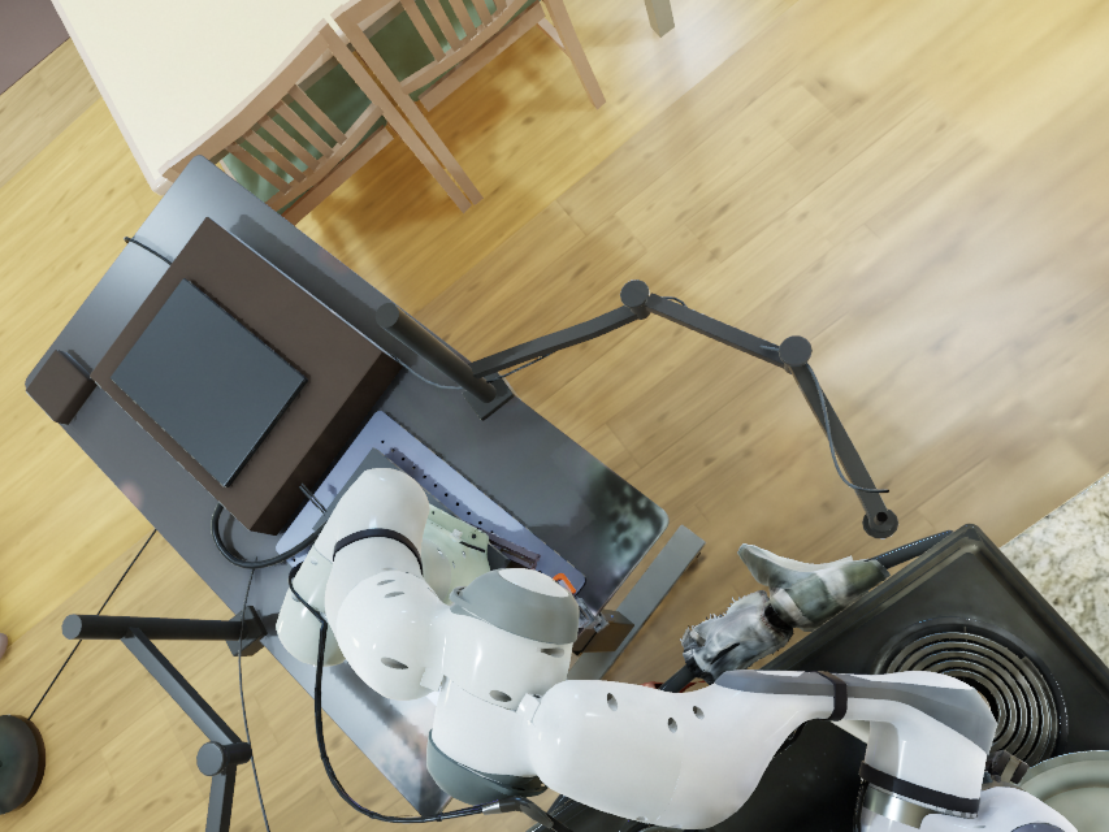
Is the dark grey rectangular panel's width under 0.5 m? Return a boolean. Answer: True
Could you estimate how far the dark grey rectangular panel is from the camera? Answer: About 1.63 m.
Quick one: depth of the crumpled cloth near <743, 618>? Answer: About 1.33 m.
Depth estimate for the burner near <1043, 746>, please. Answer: About 1.12 m.
